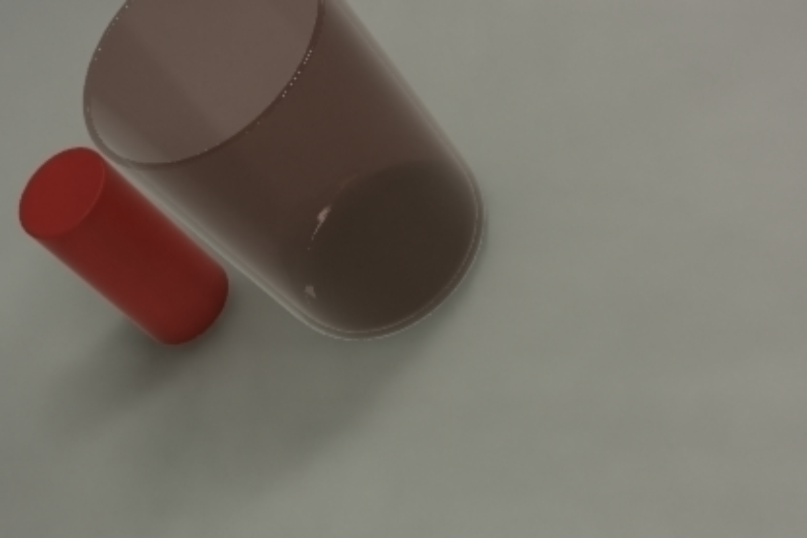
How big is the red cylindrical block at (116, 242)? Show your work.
Real span ≈ 6.4 cm
Opposite edges: (36, 169), (210, 327)
Span in the image = √((210 − 36)² + (327 − 169)²) = 235 px
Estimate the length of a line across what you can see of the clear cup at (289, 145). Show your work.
Real span ≈ 6.3 cm
Opposite edges: (207, 243), (378, 42)
Span in the image = √((378 − 207)² + (243 − 42)²) = 264 px
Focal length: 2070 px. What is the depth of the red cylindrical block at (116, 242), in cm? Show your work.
Distance from the camera = focal length × real span / span in the image = 2070 × 6.4 / 235 = 56.4 cm
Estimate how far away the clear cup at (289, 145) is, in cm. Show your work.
Distance from the camera = focal length × real span / span in the image = 2070 × 6.3 / 264 = 49.4 cm
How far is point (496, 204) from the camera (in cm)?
54.0
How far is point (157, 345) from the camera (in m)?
0.57
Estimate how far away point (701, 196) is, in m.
0.51
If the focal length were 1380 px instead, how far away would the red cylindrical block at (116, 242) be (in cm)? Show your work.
Distance from the camera = focal length × real span / span in the image = 1380 × 6.4 / 235 = 37.6 cm
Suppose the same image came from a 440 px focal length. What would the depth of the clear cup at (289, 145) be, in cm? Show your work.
Distance from the camera = focal length × real span / span in the image = 440 × 6.3 / 264 = 10.5 cm
